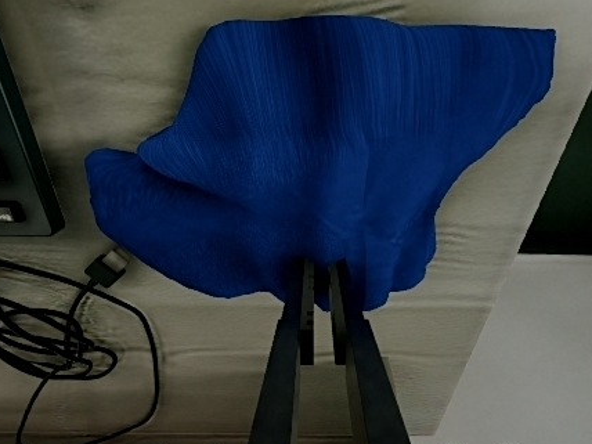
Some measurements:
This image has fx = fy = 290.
Prompt: Give the along-axis distance from the fingertip plane to the black cable at 105,264. Report lengths in millimeters.
Response: Estimated 34 mm.

Prompt: Left or right of the gripper: the black cable at 105,264?
Response: left

Prompt: up or down in the cam view to aim at the black cable at 105,264
Response: Down, in the image.

